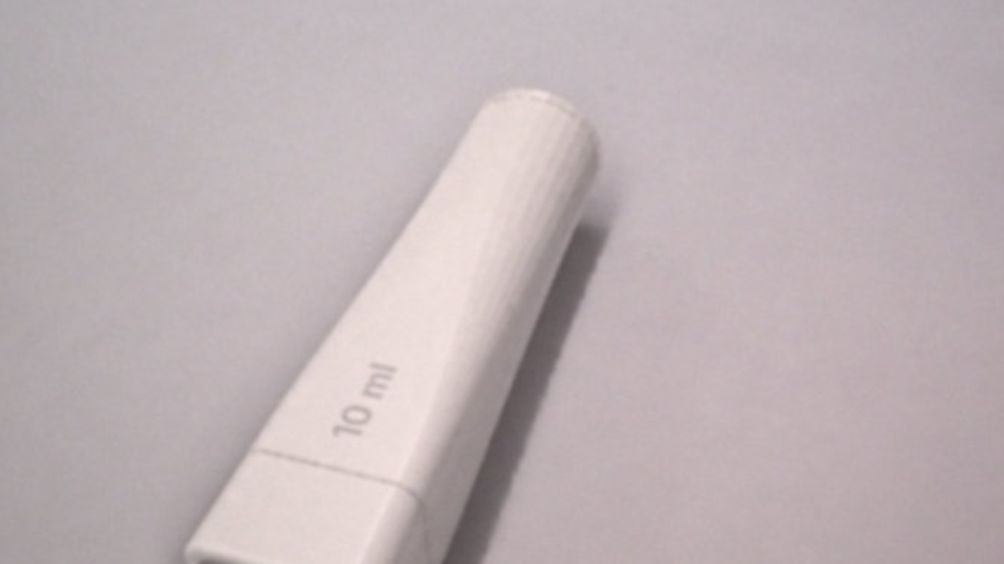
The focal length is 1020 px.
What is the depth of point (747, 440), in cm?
13.2
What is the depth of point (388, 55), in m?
0.21
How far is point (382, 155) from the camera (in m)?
0.18
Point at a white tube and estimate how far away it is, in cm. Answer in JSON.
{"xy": [335, 548], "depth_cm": 9.5}
